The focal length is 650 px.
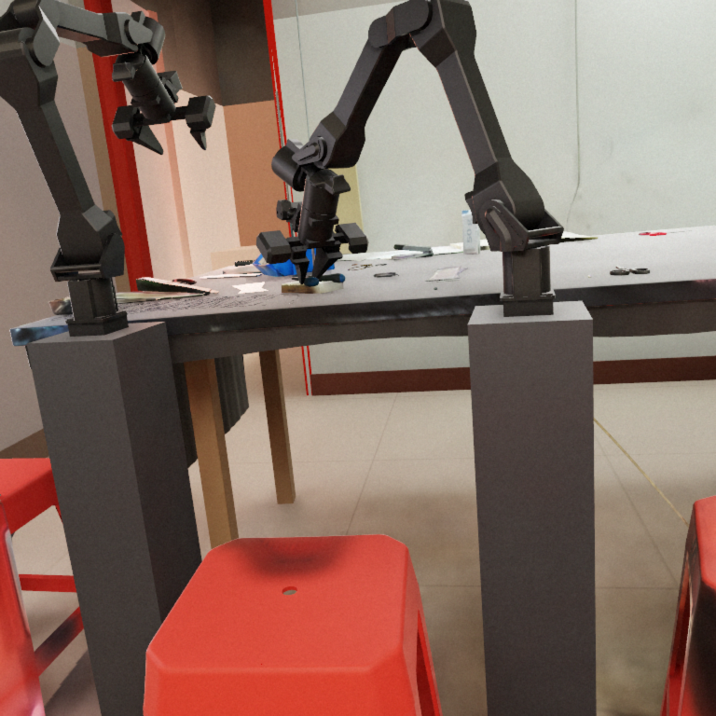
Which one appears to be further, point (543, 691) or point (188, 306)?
point (188, 306)

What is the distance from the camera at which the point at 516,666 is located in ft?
2.83

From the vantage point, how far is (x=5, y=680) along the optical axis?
3.734ft

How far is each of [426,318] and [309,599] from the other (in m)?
0.46

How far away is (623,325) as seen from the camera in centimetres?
98.3

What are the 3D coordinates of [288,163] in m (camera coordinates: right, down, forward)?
(-0.112, -0.312, 1.049)

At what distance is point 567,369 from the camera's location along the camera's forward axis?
2.482 ft

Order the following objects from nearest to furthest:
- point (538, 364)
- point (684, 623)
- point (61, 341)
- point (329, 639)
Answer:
point (329, 639) < point (538, 364) < point (61, 341) < point (684, 623)

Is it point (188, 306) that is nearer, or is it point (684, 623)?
point (684, 623)

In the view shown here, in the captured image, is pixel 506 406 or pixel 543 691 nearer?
pixel 506 406

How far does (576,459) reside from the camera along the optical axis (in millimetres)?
778

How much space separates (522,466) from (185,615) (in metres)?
0.44

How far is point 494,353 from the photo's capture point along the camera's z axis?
0.77 metres

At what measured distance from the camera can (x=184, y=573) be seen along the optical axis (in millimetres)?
1055

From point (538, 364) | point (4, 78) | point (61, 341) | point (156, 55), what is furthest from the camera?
point (156, 55)

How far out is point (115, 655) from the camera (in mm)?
1024

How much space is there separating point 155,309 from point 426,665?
0.72 metres

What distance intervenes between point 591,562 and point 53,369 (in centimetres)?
76.6

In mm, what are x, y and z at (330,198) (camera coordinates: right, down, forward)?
(-43, -251, 1025)

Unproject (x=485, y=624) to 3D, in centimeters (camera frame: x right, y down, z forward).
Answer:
(16.7, 35.0, 85.8)

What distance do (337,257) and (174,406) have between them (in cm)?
36.4

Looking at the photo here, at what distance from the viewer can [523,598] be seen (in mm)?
837

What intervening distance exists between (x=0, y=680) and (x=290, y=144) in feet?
3.42
